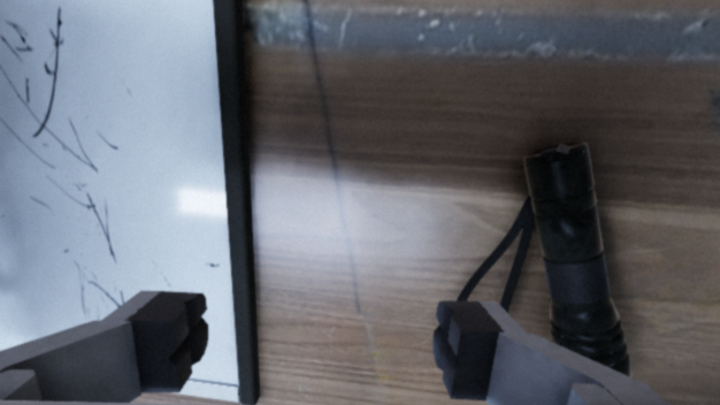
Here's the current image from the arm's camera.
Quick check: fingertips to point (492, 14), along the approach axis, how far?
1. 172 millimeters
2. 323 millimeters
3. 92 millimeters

3.

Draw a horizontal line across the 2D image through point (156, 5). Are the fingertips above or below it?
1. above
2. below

2.

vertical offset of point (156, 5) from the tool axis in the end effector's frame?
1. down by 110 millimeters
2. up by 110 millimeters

2.

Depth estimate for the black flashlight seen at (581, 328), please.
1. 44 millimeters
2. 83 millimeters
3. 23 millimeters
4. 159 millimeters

4.

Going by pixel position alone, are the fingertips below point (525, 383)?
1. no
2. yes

1.

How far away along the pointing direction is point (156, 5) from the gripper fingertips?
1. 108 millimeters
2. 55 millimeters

1.

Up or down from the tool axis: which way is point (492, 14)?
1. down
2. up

2.

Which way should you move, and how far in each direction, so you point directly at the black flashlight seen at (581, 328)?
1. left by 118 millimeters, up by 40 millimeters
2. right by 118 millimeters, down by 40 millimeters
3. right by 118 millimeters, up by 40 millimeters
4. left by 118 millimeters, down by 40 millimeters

2.

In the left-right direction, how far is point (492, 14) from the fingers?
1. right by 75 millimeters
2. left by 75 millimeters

1.

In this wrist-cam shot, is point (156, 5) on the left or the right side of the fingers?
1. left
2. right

1.

